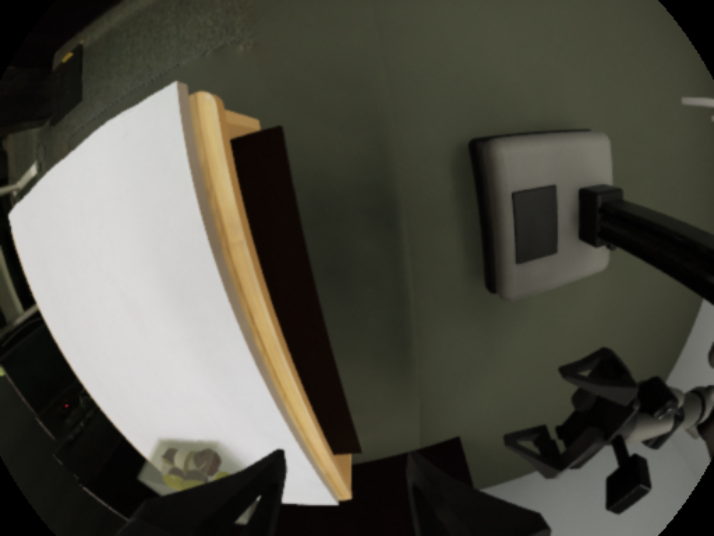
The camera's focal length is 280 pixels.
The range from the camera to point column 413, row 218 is 33.0 in.
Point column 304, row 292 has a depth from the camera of 16.3 in.
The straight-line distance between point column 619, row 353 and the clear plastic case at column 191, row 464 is 82.5 in.
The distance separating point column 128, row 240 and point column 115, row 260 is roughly 1.7 in.
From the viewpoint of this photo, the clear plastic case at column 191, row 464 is 12.9 in away.
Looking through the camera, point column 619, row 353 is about 44.3 in away.
